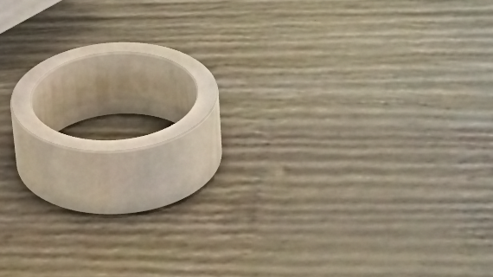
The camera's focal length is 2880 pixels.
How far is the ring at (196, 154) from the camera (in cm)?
57.0
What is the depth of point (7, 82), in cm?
61.5
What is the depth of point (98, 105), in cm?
59.8
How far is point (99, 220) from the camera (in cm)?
56.9
